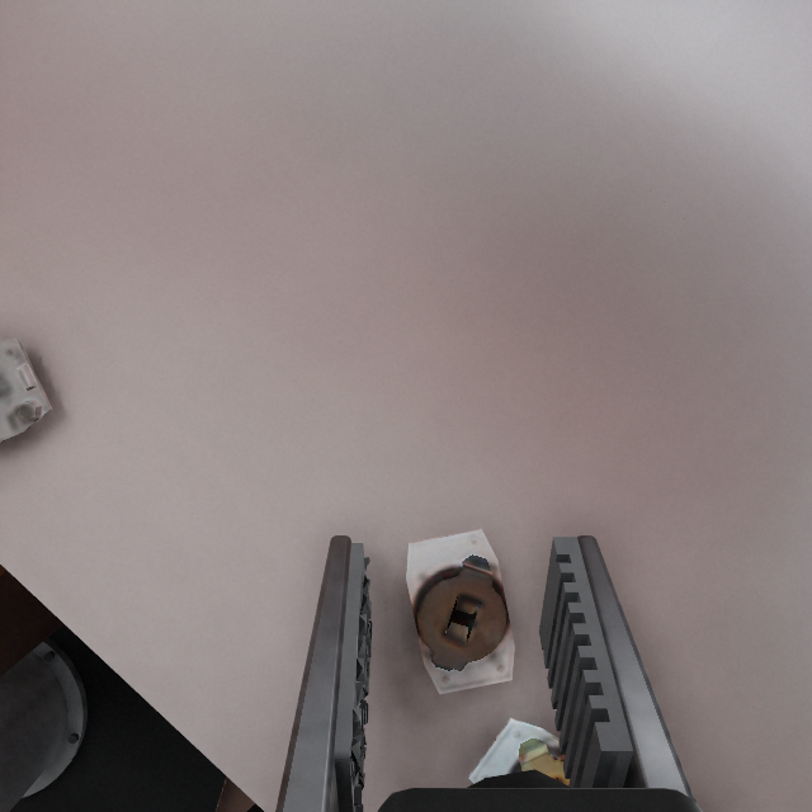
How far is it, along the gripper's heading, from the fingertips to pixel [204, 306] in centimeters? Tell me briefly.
Something like 3.8 cm.
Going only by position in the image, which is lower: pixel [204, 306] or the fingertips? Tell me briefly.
In the image, the fingertips appear lower than pixel [204, 306].
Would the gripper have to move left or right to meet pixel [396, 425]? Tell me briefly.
Left, judging by the image.
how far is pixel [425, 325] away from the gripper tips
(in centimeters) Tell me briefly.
Looks like 4.9 cm.
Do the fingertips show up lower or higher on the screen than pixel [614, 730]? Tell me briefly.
The fingertips are higher in the frame.
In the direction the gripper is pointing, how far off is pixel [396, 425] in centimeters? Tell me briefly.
I'd say 2.7 cm.
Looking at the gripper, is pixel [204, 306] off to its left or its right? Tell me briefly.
Pixel [204, 306]? left.
